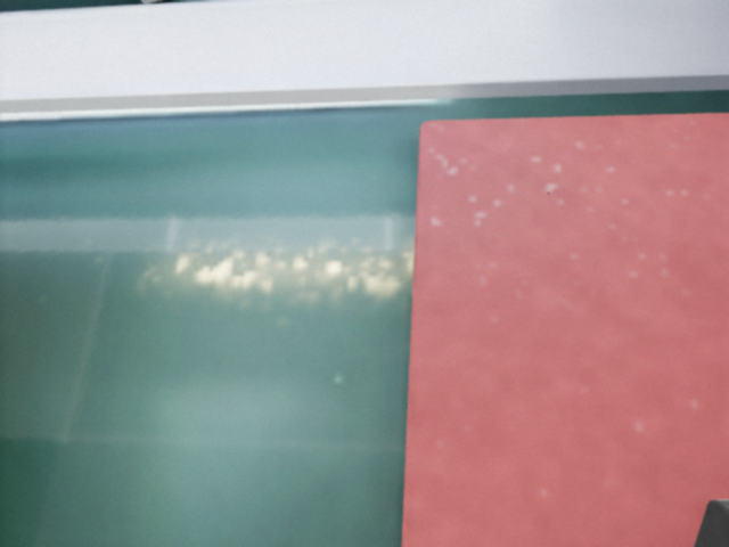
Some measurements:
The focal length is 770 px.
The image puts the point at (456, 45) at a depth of 22 cm.
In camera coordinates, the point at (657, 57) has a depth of 21 cm.
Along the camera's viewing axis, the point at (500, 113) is 22 cm out.
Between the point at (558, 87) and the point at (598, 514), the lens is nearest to the point at (598, 514).
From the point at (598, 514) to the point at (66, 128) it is 19 cm.
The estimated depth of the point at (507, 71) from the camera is 22 cm.
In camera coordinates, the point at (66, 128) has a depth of 24 cm.
